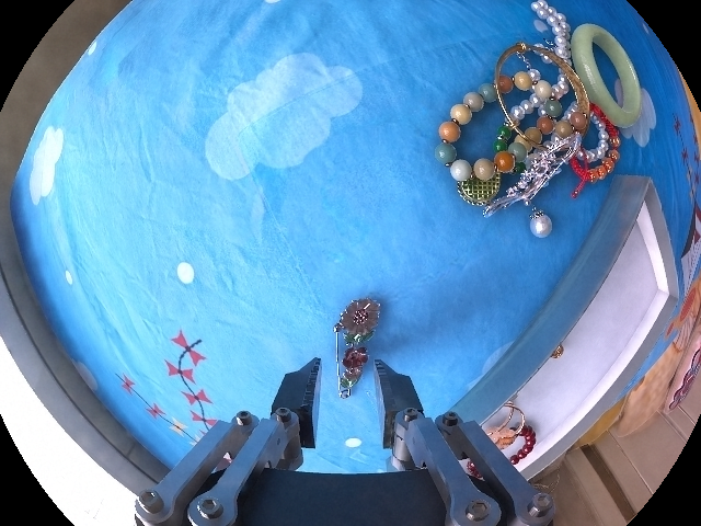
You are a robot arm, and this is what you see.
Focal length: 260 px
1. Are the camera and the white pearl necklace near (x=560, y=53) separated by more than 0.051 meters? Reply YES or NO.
YES.
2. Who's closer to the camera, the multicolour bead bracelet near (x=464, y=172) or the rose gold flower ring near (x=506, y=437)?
Pretty sure it's the multicolour bead bracelet.
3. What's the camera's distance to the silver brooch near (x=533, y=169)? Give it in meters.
Around 0.096 meters.
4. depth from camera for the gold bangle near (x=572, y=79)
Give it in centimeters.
Maybe 8.4 centimeters.
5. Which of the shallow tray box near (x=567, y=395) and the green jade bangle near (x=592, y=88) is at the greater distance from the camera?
Farther: the shallow tray box
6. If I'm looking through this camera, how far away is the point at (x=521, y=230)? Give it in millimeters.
Looks like 129 millimeters.
